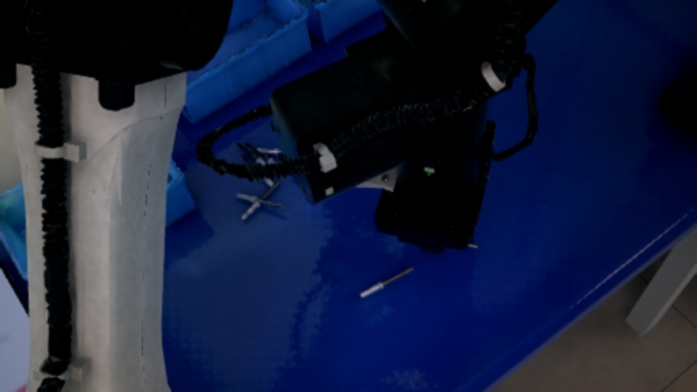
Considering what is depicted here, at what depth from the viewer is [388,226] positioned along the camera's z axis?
1.549 ft

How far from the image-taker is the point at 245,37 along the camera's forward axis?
0.716m

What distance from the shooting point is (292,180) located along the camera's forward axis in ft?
2.049

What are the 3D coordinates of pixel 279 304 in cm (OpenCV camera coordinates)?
(-5.5, 8.6, 56.5)

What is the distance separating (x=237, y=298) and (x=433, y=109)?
0.293 metres

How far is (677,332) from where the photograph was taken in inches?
50.79

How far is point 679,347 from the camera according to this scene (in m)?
1.276

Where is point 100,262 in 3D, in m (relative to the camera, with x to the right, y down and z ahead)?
(-0.106, 0.028, 0.303)

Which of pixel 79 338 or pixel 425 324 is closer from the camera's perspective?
pixel 79 338

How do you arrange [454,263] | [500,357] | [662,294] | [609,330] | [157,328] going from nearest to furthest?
1. [157,328]
2. [500,357]
3. [454,263]
4. [662,294]
5. [609,330]

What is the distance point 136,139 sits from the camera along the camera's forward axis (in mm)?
292

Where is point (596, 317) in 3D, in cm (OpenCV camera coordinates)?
(46.1, 22.6, 131.8)

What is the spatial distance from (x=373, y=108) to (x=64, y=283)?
0.172 metres

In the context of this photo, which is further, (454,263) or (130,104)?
(454,263)

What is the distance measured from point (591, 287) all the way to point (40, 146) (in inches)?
16.57

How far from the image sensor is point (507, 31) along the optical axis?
1.025 feet

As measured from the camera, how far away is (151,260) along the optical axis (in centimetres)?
33.5

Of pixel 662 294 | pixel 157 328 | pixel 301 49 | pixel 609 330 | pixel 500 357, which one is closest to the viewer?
pixel 157 328

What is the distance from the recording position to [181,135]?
66.1 cm

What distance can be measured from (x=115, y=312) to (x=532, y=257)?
1.163 feet

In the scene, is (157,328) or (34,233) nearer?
(34,233)

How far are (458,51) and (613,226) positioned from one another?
0.304 m

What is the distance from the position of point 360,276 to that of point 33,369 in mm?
285
